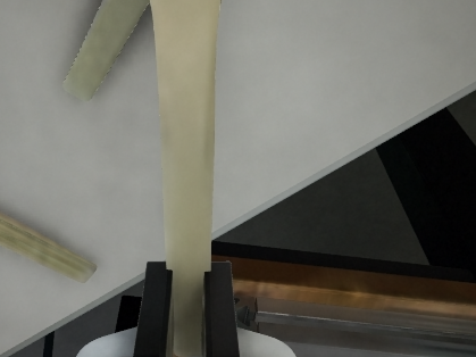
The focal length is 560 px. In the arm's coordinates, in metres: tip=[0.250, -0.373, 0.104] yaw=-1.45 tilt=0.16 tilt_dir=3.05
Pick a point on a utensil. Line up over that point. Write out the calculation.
Utensil: pixel (82, 73)
Where the gripper would land: (196, 169)
Gap right in the picture ≈ -0.036 m
Gap up in the picture ≈ 0.037 m
Picture right, in the arm's axes = (cos(yaw), sin(yaw)) = (cos(-1.45), sin(-1.45)) = (0.121, -0.993)
Picture up, in the arm's axes = (-sin(yaw), cos(yaw)) = (0.993, 0.121)
Move = gap right × picture right + gap up × picture up = -0.036 × (0.121, -0.993) + 0.037 × (0.993, 0.121) = (0.032, 0.040) m
Goal = tip + move = (0.250, -0.373) + (0.032, 0.040) = (0.282, -0.333) m
Length of the move = √(0.032² + 0.040²) = 0.051 m
Already lined up (within 0.02 m)? 0.051 ≥ 0.02, so no
